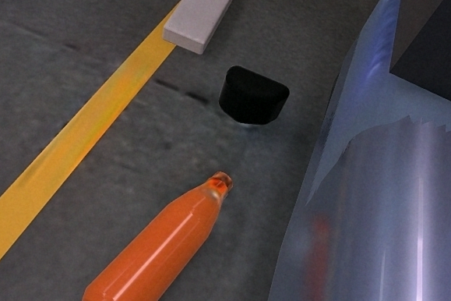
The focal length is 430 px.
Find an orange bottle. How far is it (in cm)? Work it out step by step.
Location: (154, 262)
Edges: (144, 228), (184, 267)
Span in pixels = √((184 − 144)² + (267 − 228)²) = 56 px
Physical span ≈ 5.9 cm
Distance = focal length × physical span / span in pixels = 430 × 5.9 / 56 = 45.3 cm
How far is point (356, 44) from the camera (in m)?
0.526
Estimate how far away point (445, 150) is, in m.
0.275
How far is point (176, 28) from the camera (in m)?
0.675
